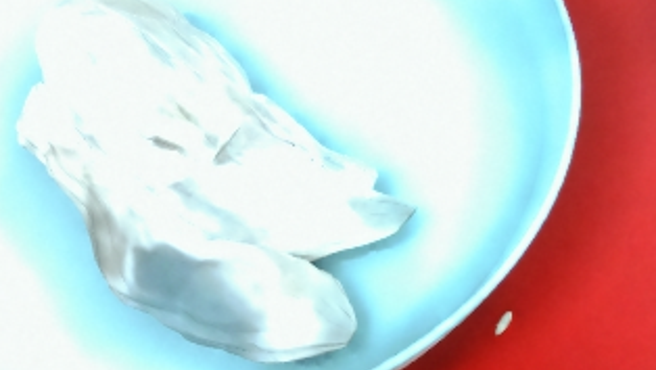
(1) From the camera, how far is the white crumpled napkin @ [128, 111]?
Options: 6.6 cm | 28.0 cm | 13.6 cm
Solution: 28.0 cm
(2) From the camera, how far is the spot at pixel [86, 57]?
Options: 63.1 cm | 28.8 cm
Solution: 28.8 cm
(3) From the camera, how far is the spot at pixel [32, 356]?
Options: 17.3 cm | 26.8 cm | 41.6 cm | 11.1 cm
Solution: 26.8 cm
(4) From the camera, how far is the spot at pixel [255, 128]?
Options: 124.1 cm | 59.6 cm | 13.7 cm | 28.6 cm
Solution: 28.6 cm
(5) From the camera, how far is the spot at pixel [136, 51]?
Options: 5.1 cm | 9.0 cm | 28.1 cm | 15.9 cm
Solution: 28.1 cm
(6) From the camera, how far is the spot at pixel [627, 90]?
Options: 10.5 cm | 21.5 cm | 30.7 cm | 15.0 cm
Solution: 30.7 cm
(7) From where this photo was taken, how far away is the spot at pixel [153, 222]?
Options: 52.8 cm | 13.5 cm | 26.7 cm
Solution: 26.7 cm
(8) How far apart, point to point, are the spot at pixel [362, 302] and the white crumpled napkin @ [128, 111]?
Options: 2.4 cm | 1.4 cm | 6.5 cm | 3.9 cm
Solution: 6.5 cm
